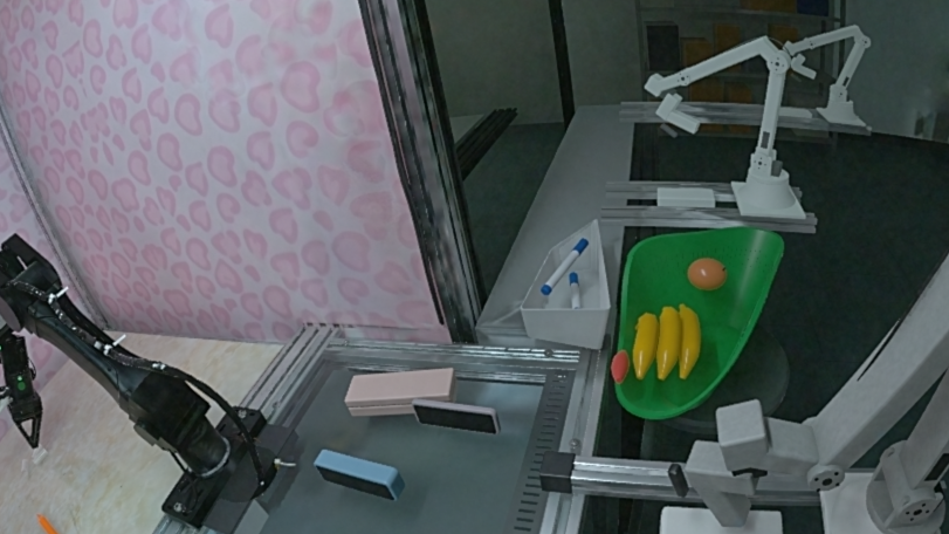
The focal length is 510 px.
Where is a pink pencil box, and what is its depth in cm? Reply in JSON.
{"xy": [365, 387], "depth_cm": 65.7}
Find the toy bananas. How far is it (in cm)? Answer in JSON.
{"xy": [682, 336], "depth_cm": 63.4}
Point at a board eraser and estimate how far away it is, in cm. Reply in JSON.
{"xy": [426, 409], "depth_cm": 60.7}
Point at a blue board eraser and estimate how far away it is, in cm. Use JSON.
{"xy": [380, 484], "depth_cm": 52.7}
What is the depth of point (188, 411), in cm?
58.3
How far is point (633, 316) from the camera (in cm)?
70.6
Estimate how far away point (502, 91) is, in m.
1.773
